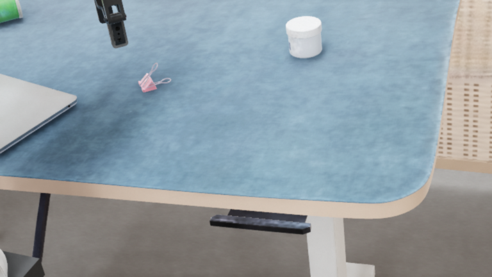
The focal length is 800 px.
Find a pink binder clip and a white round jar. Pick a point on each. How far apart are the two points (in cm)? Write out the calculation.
Pink binder clip: pixel (149, 86), depth ≈ 118.3 cm
White round jar: pixel (308, 50), depth ≈ 119.6 cm
Gap in the image plane ≈ 24.2 cm
Depth gap = 119.6 - 118.3 = 1.3 cm
Total distance = √(gap in the image plane² + depth gap²) = √(24.2² + 1.3²) = 24.2 cm
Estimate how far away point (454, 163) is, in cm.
203.9
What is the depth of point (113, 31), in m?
1.070
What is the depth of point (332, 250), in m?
1.387
